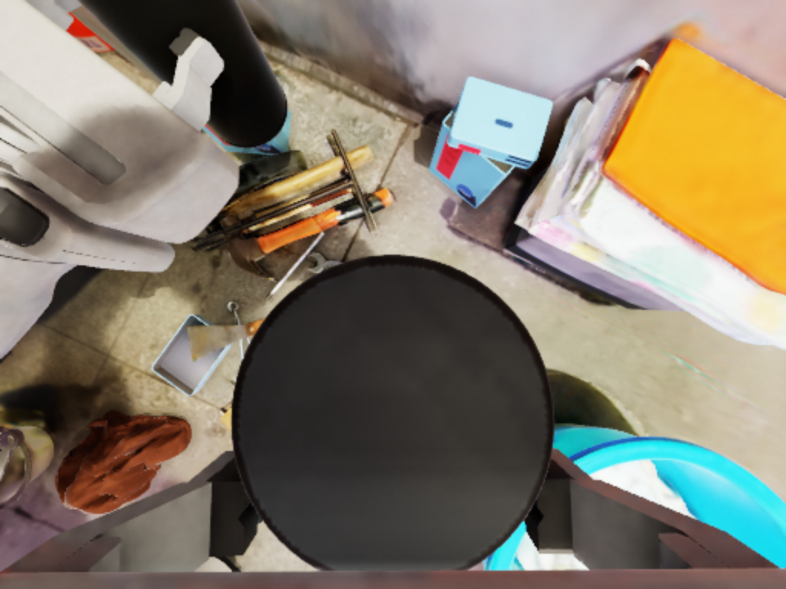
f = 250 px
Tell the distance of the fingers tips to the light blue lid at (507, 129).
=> About 38.5 cm
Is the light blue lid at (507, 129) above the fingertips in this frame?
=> Yes
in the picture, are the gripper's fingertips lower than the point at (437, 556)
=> No
